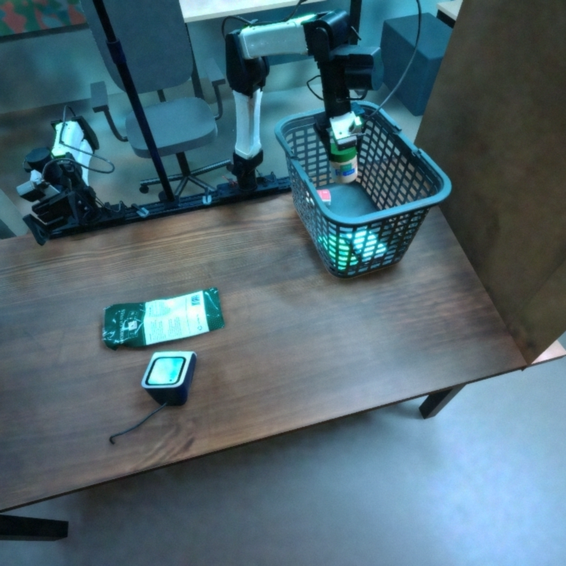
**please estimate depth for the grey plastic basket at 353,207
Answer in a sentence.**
The grey plastic basket at 353,207 has a depth from the camera of 111.9 cm.

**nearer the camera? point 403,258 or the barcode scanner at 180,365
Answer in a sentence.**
Of the barcode scanner at 180,365 and point 403,258, the one nearer the lens is the barcode scanner at 180,365.

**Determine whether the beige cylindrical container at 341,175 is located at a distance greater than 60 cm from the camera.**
Yes.

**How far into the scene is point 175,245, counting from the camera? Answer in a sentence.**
Along the camera's viewing axis, point 175,245 is 110.1 cm out.

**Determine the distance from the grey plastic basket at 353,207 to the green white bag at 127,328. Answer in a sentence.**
From the grey plastic basket at 353,207 to the green white bag at 127,328 it is 72.9 cm.

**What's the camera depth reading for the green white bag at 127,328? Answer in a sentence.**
Along the camera's viewing axis, the green white bag at 127,328 is 89.9 cm out.

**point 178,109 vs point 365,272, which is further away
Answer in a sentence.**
Of point 178,109 and point 365,272, the one with the larger depth is point 178,109.

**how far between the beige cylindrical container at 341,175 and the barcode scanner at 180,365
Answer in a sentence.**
A straight line from the beige cylindrical container at 341,175 to the barcode scanner at 180,365 would be 59.2 cm long.

